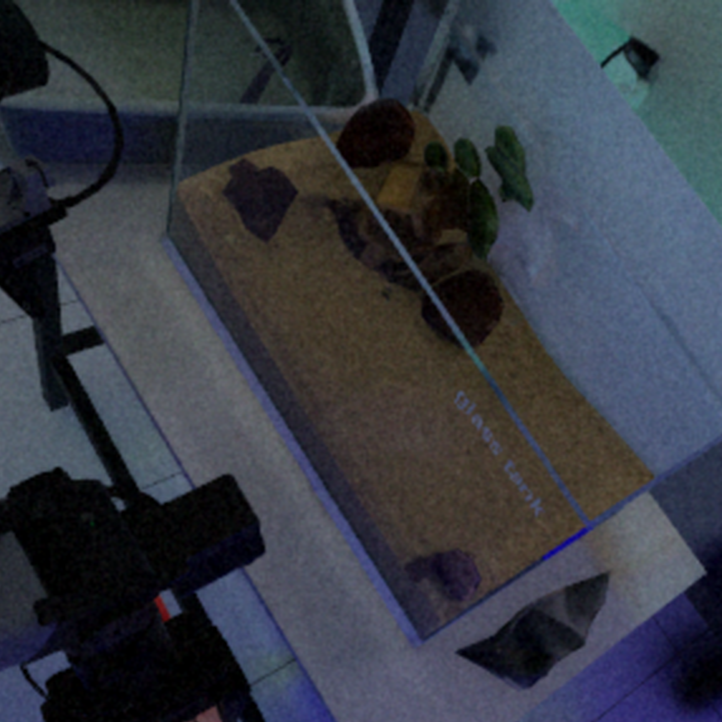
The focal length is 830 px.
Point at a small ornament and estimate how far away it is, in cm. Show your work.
Pixel: (440, 205)
Endpoints: (419, 161), (464, 266)
Size in pixels = sqrt((464 - 419)^2 + (266 - 161)^2) = 114 px
Actual size ≈ 12.2 cm
Depth = focal length * actual size / size in pixels = 830 * 12.2 / 114 = 88.8 cm
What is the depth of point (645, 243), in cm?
78.3
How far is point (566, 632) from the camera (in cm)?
83.4
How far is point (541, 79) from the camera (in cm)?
79.7
